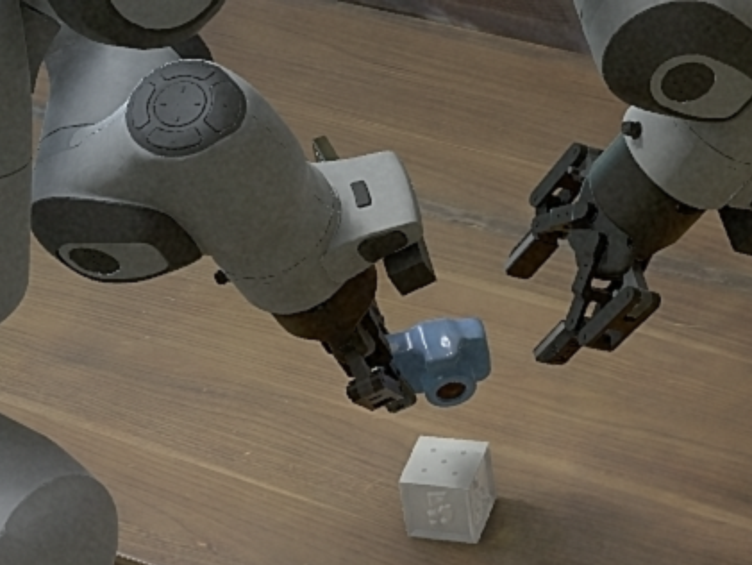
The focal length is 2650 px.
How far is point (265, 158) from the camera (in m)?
1.583
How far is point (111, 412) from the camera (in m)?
2.077
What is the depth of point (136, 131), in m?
1.567
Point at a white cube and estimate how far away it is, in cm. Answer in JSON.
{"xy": [459, 506], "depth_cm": 189.8}
